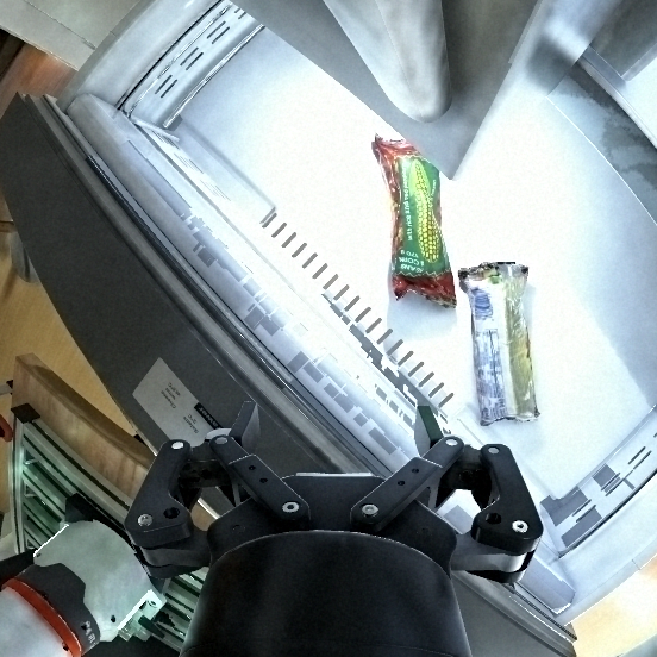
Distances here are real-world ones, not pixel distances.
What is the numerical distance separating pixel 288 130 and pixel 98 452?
47.8 cm

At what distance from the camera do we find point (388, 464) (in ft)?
0.926

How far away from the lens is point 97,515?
403 millimetres

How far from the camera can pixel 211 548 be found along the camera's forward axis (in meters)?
0.106

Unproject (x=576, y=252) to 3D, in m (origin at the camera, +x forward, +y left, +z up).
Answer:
(0.343, -0.262, 0.080)

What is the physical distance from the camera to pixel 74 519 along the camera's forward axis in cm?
39.8

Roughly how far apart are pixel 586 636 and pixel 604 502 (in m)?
1.611

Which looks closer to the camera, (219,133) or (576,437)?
(576,437)

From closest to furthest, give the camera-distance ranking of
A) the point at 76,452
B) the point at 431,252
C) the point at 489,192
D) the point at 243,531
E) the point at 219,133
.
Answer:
the point at 243,531 → the point at 431,252 → the point at 489,192 → the point at 219,133 → the point at 76,452

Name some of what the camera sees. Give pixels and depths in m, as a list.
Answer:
- red green food packet (419, 207): 0.327 m
- crumpled food packet (512, 351): 0.330 m

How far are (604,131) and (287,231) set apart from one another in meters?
0.315

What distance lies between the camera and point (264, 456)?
26.4 centimetres

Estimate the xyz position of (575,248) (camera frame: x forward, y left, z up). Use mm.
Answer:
(342, -261, 85)

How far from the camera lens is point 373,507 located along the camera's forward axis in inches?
4.48

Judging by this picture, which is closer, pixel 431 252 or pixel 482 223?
pixel 431 252

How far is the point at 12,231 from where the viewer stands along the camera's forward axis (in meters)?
1.158

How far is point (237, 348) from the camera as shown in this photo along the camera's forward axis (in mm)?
283

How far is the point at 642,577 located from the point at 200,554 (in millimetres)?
1860
